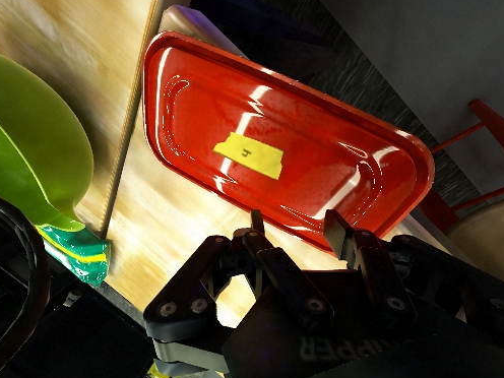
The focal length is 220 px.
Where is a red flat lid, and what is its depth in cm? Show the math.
Position in the image: (215, 122)
Edges: (141, 86), (409, 212)
Span in the image = sqrt((409 - 141)**2 + (212 - 86)**2) = 296 px
True span ~ 24.1 cm
Distance = focal length * true span / span in the image = 220 * 24.1 / 296 = 17.9 cm
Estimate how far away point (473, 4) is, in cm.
69.3
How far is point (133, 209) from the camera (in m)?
0.33
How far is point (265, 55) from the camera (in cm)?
26.0
